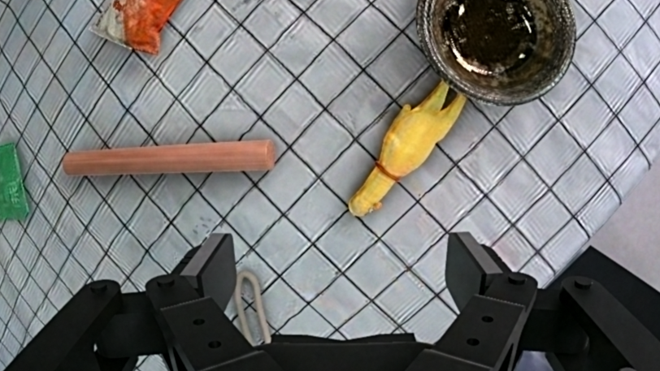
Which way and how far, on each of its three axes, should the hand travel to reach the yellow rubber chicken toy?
That's 48mm to the right, 13mm up and 181mm forward.
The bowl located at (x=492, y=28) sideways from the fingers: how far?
Roughly 134mm to the right.
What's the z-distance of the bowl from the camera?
Looks like 335mm.
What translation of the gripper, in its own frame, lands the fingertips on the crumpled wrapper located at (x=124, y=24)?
206mm to the left, 125mm up and 230mm forward, relative to the hand.
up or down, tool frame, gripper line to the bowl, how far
Estimate: 112mm up.
